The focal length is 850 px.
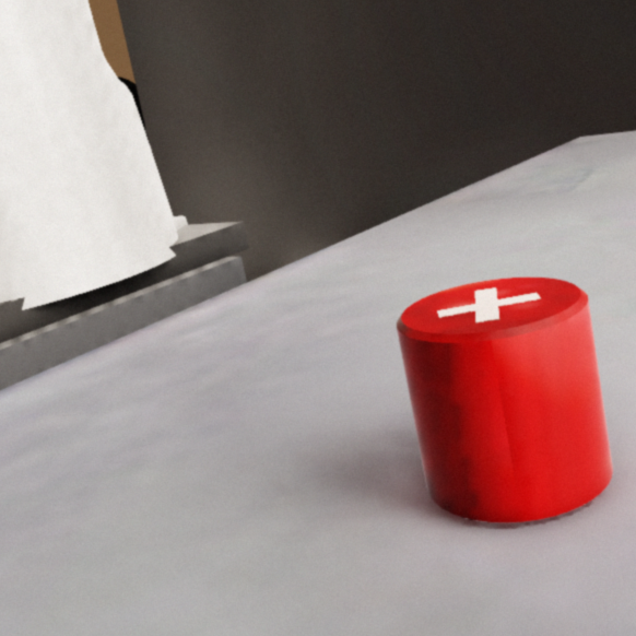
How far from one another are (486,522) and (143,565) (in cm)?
5.6

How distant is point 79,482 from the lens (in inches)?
7.19

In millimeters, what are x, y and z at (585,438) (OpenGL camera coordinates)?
(41, -18, -130)

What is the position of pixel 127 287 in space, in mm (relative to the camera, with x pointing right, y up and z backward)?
(-83, 14, -373)

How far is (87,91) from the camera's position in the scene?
0.360 m

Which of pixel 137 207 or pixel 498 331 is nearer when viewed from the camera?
pixel 498 331

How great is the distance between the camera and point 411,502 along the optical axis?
0.478 ft

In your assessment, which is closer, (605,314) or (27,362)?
(605,314)

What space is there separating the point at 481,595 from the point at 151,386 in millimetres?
137

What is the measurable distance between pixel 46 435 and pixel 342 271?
0.462 ft

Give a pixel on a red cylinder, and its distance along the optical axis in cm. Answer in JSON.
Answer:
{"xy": [532, 374], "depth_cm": 12.5}

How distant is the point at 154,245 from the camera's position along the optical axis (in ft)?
1.240

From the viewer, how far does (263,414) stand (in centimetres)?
19.8

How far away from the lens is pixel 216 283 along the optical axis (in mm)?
398

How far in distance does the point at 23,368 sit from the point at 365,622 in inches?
9.56

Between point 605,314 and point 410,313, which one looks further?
point 605,314

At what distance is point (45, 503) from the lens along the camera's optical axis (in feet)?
0.578

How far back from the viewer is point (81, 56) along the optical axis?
35.9 cm
